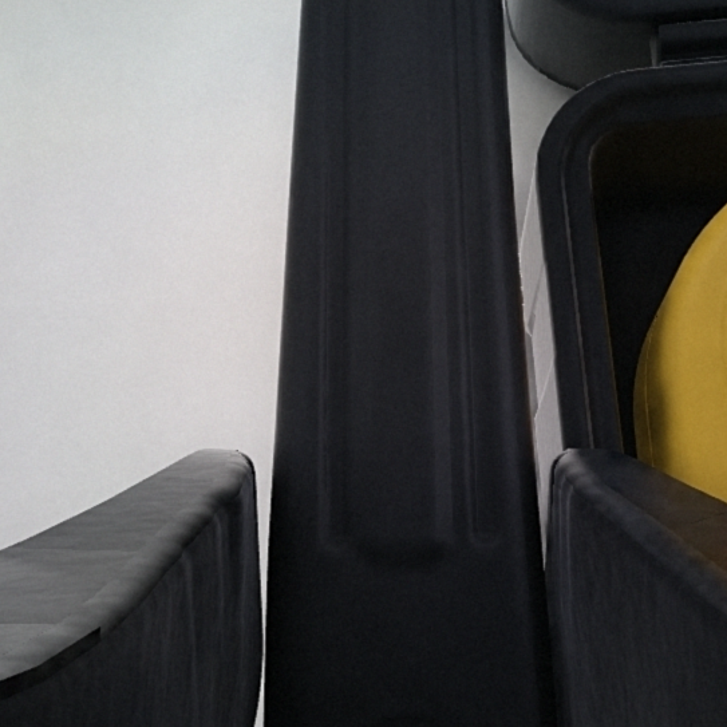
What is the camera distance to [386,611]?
3.39 inches

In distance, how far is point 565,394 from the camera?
123 mm

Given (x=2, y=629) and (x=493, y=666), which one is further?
(x=493, y=666)

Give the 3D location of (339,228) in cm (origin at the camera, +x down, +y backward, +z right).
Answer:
(-1.3, -9.5, -0.2)

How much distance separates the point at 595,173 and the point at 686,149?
13mm

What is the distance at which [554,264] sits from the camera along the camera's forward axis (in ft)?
0.420

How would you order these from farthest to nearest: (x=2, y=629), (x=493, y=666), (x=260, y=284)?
(x=260, y=284)
(x=493, y=666)
(x=2, y=629)

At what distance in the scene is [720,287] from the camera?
0.124 m

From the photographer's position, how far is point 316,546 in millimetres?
88

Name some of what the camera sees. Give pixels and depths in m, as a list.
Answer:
- adjustable wrench (359, 655): 0.085 m

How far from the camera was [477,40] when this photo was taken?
0.324ft

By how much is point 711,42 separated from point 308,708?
0.110 meters

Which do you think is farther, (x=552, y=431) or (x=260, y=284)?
(x=260, y=284)

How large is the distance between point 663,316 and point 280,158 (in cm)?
7.4

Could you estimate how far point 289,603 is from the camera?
0.087m

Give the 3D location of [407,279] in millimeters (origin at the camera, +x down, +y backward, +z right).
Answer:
(-8, -92, 4)

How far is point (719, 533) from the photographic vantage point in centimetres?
6.3

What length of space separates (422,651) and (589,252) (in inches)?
2.53
